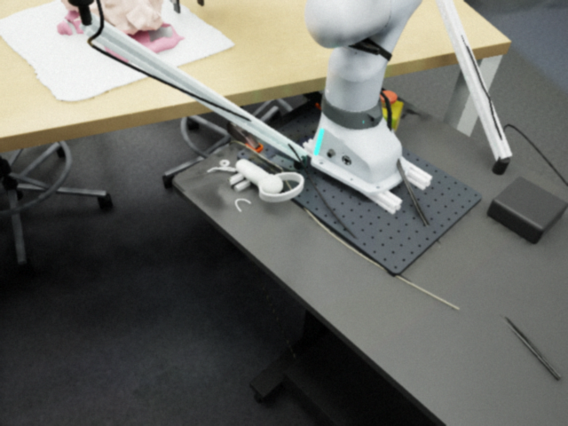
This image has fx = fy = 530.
I want the depth gap: how far behind the light gray gadget near (260, 177) is the point at (179, 293)? Round it.
85 centimeters.
Distance from camera to the chair near (106, 201): does it exceed 97 centimeters? Answer yes or no.
Yes.
Figure out the depth difference between the point at (153, 337) and the closer point at (62, 31)
Round it.
60 centimeters.
Which one is closer up, the point at (266, 47) or the point at (512, 201)?
The point at (512, 201).
how far away is the chair near (106, 201) from the light gray gadget near (260, 177)
Round it.
127 centimeters.
Distance of the point at (62, 31) relative to the point at (179, 293)? Round it.
103 centimeters.
what depth is the point at (246, 49) at
Round it.
124 centimeters.
Along the viewing direction, how far away is the point at (14, 37)? Round it.
122 centimeters.
